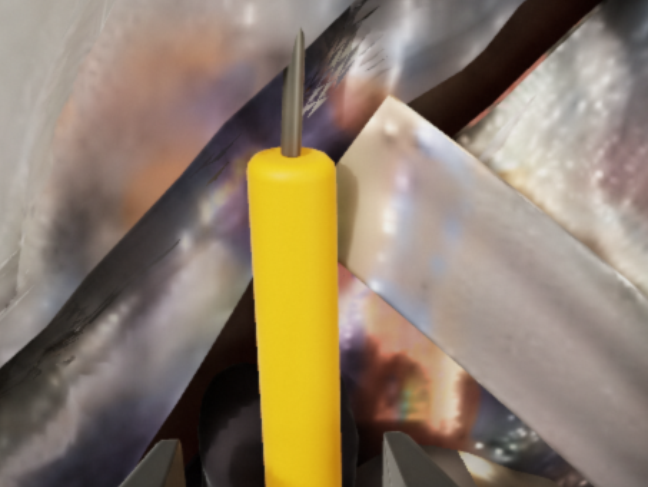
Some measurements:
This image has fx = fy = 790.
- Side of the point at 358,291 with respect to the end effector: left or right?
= right
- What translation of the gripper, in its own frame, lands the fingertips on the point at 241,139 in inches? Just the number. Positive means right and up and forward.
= (-0.2, 1.8, 0.4)
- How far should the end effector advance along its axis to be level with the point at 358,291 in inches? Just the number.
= 1.2
